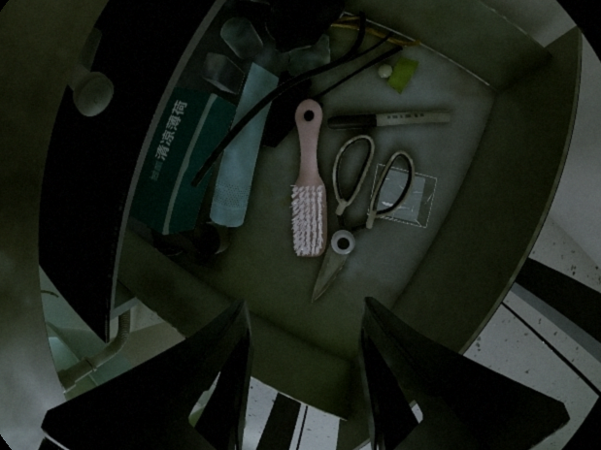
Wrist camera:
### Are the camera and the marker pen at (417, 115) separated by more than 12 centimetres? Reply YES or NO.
YES.

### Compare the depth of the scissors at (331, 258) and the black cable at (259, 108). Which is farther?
The scissors.

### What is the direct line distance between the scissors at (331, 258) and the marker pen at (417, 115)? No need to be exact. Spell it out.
Seventeen centimetres.

